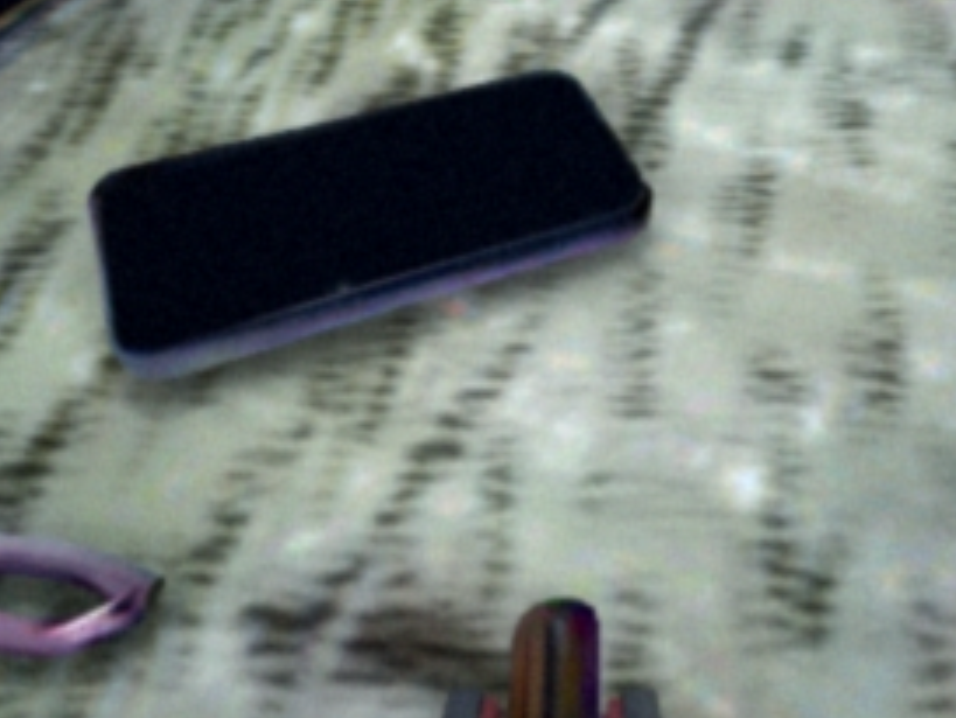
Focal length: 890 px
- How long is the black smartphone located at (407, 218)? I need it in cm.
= 14.0
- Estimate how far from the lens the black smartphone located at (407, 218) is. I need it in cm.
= 23.5
